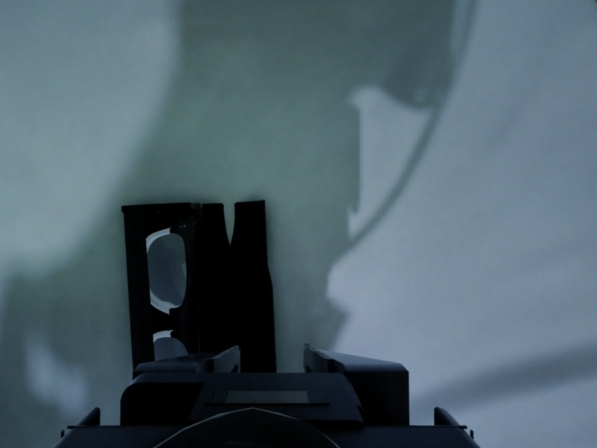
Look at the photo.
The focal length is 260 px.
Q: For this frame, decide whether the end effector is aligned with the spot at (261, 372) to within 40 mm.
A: Yes
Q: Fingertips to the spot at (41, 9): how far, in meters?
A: 0.294
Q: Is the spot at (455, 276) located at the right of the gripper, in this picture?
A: Yes
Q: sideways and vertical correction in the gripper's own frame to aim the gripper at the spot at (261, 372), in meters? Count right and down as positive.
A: -0.007, 0.022
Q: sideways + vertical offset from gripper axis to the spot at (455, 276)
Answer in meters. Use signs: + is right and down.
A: 0.133, -0.042
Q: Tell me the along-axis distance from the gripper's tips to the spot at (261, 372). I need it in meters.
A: 0.022
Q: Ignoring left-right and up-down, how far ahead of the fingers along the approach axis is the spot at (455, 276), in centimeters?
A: 2.9
